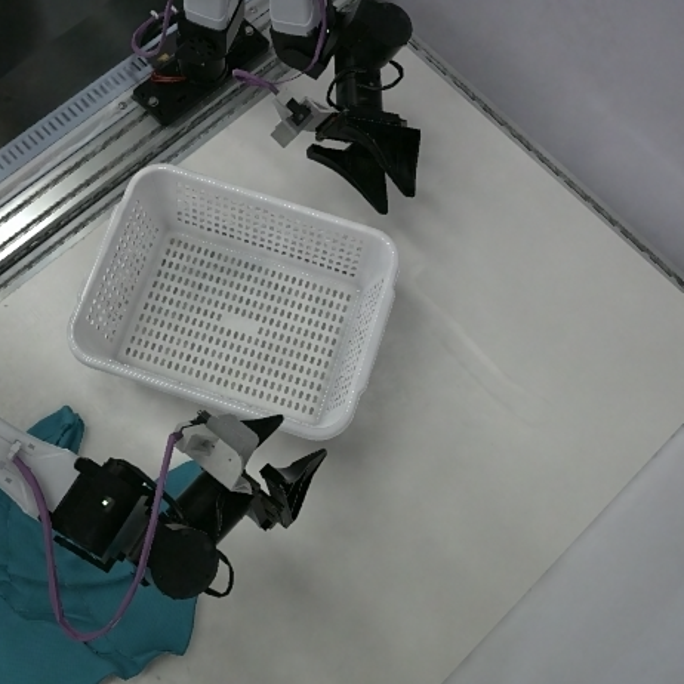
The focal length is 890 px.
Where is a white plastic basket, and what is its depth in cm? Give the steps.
Location: (111, 357)
Endpoints: (94, 252), (378, 346)
Size in the image = √((378 − 94)² + (346 − 252)²) = 299 px
Real size ≈ 34.6 cm
Depth = focal length × real size ÷ size in the image = 890 × 34.6 ÷ 299 = 103.0 cm
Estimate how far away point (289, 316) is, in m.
1.143
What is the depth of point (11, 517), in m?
1.038
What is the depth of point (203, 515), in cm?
80.5
